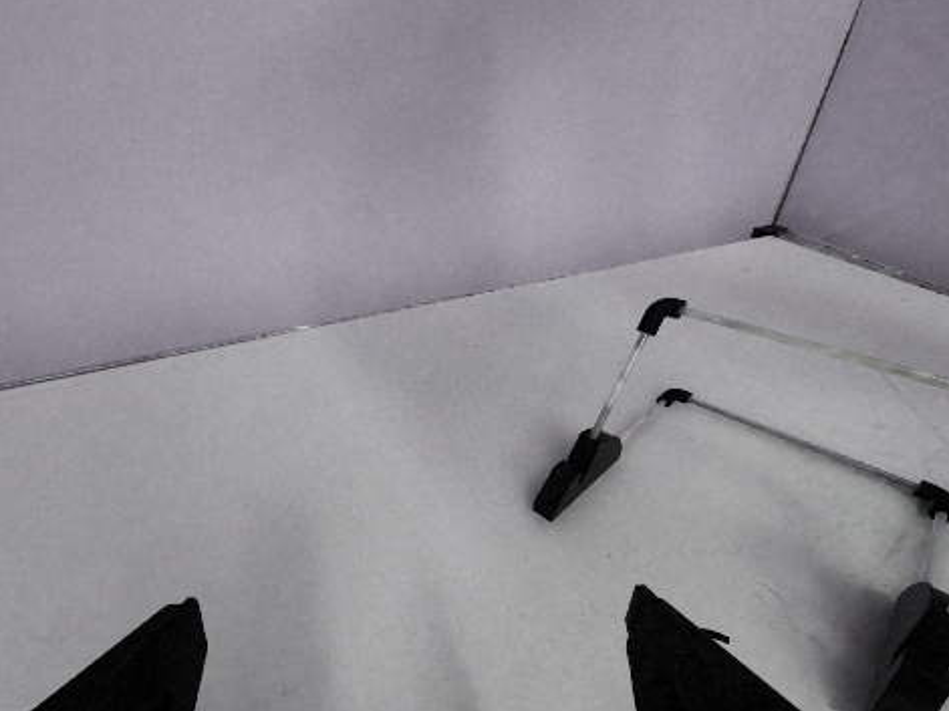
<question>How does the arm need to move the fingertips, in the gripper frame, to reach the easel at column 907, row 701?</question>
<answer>Right by 18.7 centimetres, down by 10.0 centimetres and forward by 4.3 centimetres</answer>
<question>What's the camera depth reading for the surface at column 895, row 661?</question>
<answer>18.7 centimetres</answer>
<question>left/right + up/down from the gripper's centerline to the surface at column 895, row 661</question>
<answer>Right by 19.2 centimetres and down by 9.6 centimetres</answer>
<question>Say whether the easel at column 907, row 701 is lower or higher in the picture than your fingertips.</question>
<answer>Lower</answer>
